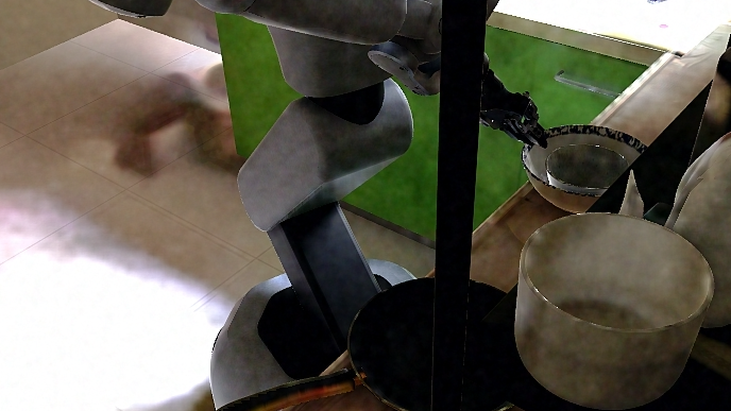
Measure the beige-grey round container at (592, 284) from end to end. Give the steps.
Real size ≈ 12.2 cm
Edge pixels: (573, 403), (636, 216)
Apparent size = sqrt((636 - 573)^2 + (403 - 216)^2) = 197 px
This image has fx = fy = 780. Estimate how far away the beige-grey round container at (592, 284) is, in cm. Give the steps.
Distance from the camera = focal length * real size / apparent size = 780 * 12.2 / 197 = 48.3 cm
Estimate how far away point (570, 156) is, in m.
1.12
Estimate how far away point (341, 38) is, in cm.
77.8
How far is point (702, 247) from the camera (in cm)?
47.6
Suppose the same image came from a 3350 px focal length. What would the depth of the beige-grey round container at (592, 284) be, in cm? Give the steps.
Distance from the camera = focal length * real size / apparent size = 3350 * 12.2 / 197 = 207.5 cm
